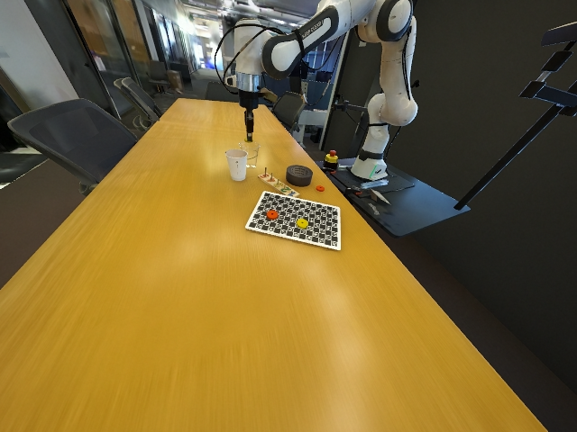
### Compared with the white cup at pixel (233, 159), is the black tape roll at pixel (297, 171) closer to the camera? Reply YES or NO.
NO

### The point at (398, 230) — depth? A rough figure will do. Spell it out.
seventy-three centimetres

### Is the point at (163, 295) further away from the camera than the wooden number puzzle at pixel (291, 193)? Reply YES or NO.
NO

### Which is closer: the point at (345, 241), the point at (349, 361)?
the point at (349, 361)

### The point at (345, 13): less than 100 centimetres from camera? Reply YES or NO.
YES

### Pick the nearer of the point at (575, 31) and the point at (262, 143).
the point at (575, 31)

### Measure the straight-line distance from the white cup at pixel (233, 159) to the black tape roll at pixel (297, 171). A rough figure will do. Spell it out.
thirty centimetres

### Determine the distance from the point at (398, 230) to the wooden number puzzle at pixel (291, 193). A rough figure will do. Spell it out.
forty-eight centimetres

